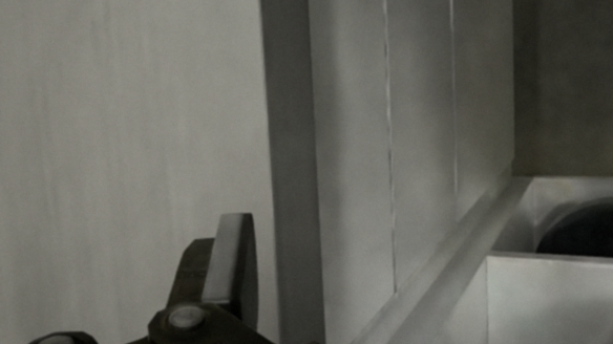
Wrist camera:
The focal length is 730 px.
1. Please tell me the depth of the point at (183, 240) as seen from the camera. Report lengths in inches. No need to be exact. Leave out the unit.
10
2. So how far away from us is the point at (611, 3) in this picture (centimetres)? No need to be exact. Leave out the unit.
102
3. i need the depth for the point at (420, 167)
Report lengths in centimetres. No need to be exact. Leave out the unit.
53
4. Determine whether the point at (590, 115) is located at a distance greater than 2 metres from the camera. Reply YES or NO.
NO.
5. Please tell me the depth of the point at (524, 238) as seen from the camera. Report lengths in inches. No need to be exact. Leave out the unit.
35
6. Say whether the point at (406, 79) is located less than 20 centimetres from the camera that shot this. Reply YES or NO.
NO.
